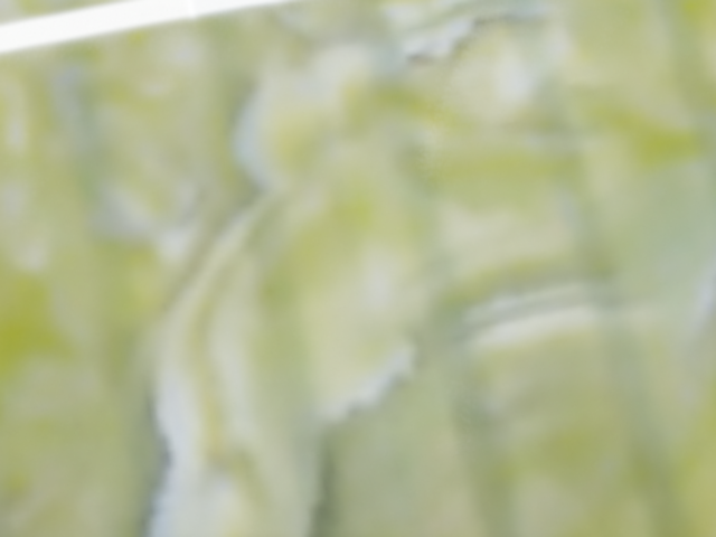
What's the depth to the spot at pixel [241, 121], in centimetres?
Along the camera's viewing axis, the spot at pixel [241, 121] is 19.2 cm out.
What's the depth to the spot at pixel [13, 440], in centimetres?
Along the camera's viewing axis, the spot at pixel [13, 440] is 17.7 cm out.
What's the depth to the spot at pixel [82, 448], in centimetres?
Along the camera's viewing axis, the spot at pixel [82, 448] is 17.7 cm out.
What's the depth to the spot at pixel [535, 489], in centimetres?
Along the camera's viewing axis, the spot at pixel [535, 489] is 17.7 cm out.
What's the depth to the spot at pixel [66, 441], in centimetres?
Along the camera's viewing axis, the spot at pixel [66, 441] is 17.8 cm out.
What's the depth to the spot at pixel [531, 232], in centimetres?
Along the camera's viewing axis, the spot at pixel [531, 232] is 18.8 cm out.
